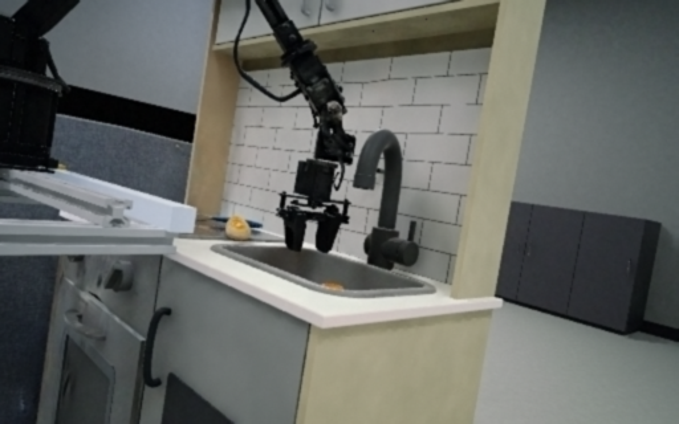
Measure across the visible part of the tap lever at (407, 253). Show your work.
Actual size ≈ 4.6 cm
Opposite edges: (403, 266), (415, 232)
Apparent size = sqrt((415 - 403)^2 + (266 - 232)^2) = 36 px
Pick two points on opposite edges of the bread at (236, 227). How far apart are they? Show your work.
Actual size ≈ 3.4 cm
Opposite edges: (225, 227), (250, 227)
Apparent size = 250 - 225 = 25 px
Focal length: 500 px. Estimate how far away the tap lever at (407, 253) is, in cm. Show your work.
Depth = focal length * actual size / apparent size = 500 * 4.6 / 36 = 63.9 cm
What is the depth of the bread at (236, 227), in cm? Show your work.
Depth = focal length * actual size / apparent size = 500 * 3.4 / 25 = 68.0 cm
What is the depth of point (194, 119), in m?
1.205
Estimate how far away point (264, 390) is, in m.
0.430
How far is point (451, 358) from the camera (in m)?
0.532
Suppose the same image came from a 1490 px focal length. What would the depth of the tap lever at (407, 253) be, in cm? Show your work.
Depth = focal length * actual size / apparent size = 1490 * 4.6 / 36 = 190.4 cm
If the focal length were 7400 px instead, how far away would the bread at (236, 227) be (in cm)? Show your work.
Depth = focal length * actual size / apparent size = 7400 * 3.4 / 25 = 1006.4 cm
